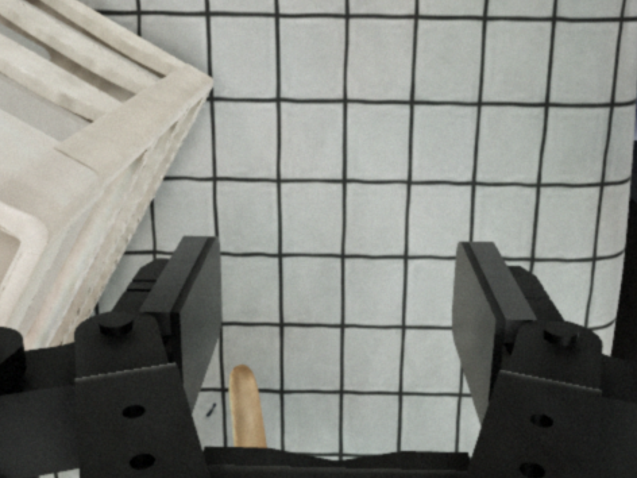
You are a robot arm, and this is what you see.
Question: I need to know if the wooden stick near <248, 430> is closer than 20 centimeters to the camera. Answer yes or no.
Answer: No

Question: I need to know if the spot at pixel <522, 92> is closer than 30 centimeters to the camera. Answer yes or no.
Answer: No

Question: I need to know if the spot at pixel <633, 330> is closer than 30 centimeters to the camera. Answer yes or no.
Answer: No

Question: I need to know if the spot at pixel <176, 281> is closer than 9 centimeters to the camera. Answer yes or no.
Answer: No

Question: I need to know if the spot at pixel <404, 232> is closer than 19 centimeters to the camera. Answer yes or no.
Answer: No

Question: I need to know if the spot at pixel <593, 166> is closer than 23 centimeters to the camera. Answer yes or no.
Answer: No

